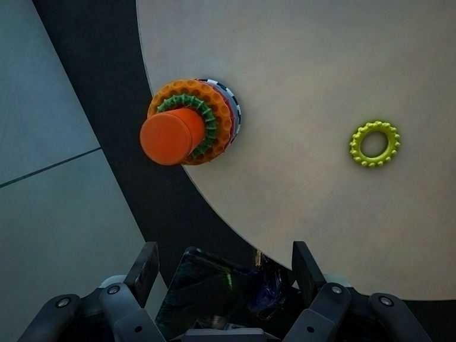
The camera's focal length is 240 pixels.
From the end effector fingertips to the green ring at x=200, y=150 it is 4.2 inches.
To point right at the yellow-green ring at x=392, y=143, I need to shift 9.4 inches right and 1.4 inches up.
The point at x=426, y=75 lies roughly 14.2 inches from the fingertips.
